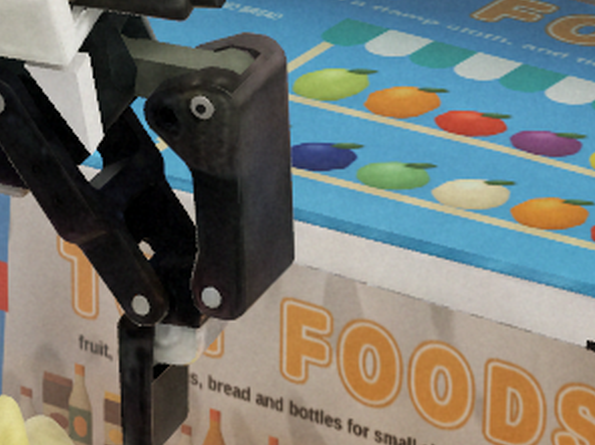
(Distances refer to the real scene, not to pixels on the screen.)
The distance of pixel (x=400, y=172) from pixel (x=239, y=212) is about 27.9 cm.
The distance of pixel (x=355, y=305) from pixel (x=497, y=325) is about 4.5 cm.
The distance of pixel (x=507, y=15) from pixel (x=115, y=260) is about 39.8 cm.
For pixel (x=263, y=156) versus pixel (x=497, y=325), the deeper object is pixel (x=497, y=325).
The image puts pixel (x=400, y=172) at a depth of 119.4 cm.
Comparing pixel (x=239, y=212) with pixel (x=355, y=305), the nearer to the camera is pixel (x=239, y=212).
